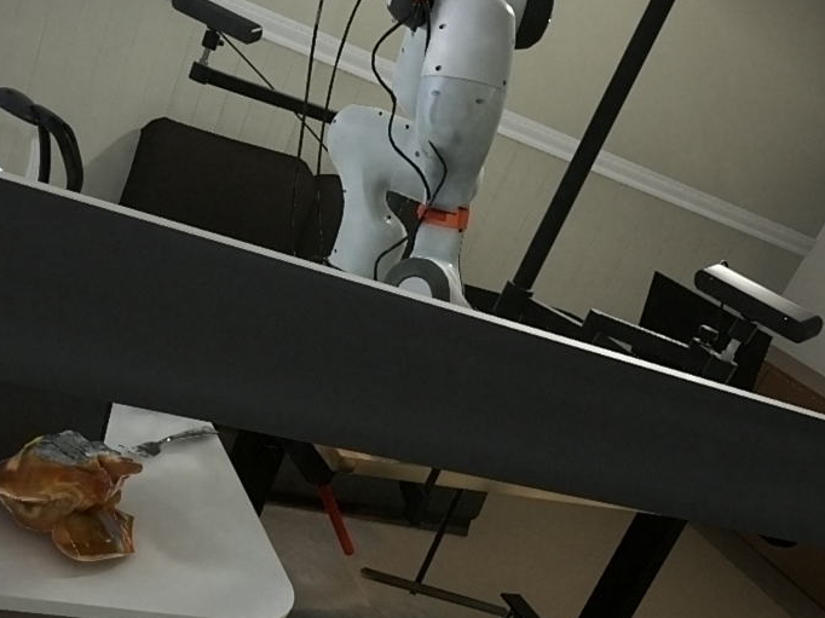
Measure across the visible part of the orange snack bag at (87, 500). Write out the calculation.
Physical span ≈ 14.5 cm
Edges: (9, 457), (132, 525)
Apparent span = √((132 − 9)² + (525 − 457)²) = 141 px
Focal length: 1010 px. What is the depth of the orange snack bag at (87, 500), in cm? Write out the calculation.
Distance from the camera = focal length × physical span ÷ apparent span = 1010 × 14.5 ÷ 141 = 103.9 cm
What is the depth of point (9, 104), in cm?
168.5
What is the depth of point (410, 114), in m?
1.491
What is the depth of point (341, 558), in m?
2.802
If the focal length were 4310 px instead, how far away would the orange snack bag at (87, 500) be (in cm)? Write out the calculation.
Distance from the camera = focal length × physical span ÷ apparent span = 4310 × 14.5 ÷ 141 = 443.2 cm
